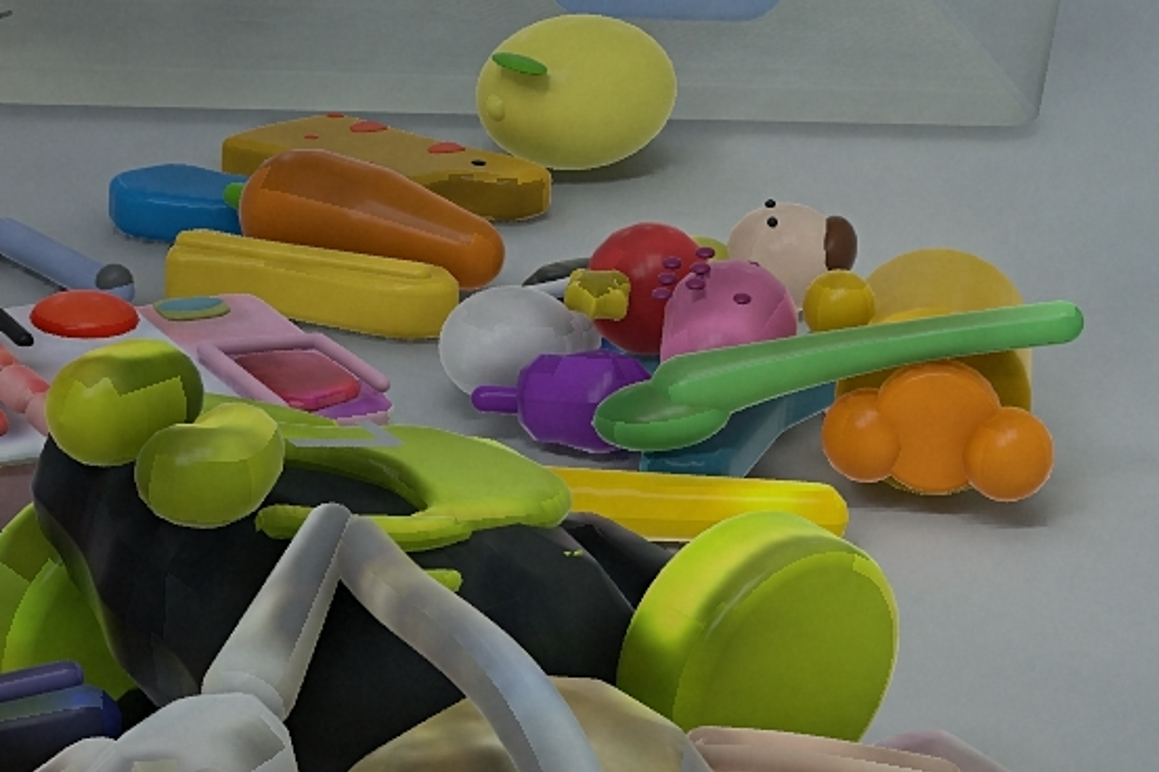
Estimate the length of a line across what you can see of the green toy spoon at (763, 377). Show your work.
Real span ≈ 9.7 cm
Edge pixels: (593, 424), (1043, 302)
Span in the image = √((1043 - 593)² + (424 - 302)²) = 466 px
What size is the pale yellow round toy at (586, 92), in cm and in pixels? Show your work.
Real span ≈ 5.4 cm
Edge pixels: (476, 92), (676, 92)
Span in the image = 676 - 476 = 200 px
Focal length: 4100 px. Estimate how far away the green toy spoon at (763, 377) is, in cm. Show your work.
Distance = focal length × real span / span in the image = 4100 × 9.7 / 466 = 85.3 cm
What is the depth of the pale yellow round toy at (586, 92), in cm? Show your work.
Distance = focal length × real span / span in the image = 4100 × 5.4 / 200 = 110.7 cm
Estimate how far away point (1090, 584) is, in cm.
83.6
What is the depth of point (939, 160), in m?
1.117
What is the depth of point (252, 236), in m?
0.968
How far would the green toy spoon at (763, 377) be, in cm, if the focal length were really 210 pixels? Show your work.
Distance = focal length × real span / span in the image = 210 × 9.7 / 466 = 4.4 cm
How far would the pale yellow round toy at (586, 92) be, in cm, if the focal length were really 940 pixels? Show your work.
Distance = focal length × real span / span in the image = 940 × 5.4 / 200 = 25.4 cm
